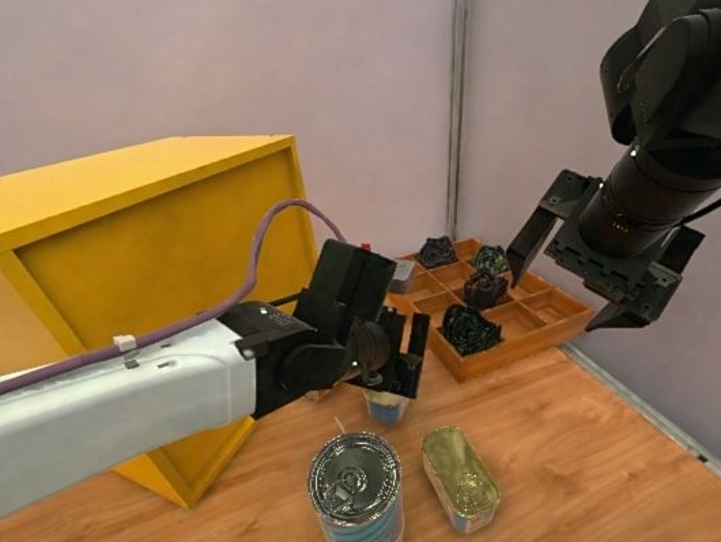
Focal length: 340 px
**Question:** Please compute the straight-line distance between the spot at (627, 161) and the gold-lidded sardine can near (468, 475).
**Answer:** Between the spot at (627, 161) and the gold-lidded sardine can near (468, 475), the distance is 321 mm.

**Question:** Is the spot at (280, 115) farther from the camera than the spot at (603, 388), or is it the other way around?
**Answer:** Depth comparison of the spot at (280, 115) and the spot at (603, 388): the farther is the spot at (280, 115).

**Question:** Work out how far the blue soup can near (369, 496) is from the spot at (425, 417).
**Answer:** The 3D distance between the blue soup can near (369, 496) and the spot at (425, 417) comes to 200 mm.

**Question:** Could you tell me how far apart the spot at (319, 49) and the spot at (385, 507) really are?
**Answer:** A straight line from the spot at (319, 49) to the spot at (385, 507) would be 728 mm long.

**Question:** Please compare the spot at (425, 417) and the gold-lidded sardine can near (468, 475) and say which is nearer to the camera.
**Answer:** Between the spot at (425, 417) and the gold-lidded sardine can near (468, 475), the lens is nearest to the gold-lidded sardine can near (468, 475).

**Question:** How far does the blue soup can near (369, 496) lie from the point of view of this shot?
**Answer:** Measured from the camera, the blue soup can near (369, 496) is 288 mm away.

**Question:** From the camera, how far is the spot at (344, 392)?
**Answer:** The spot at (344, 392) has a depth from the camera of 525 mm.

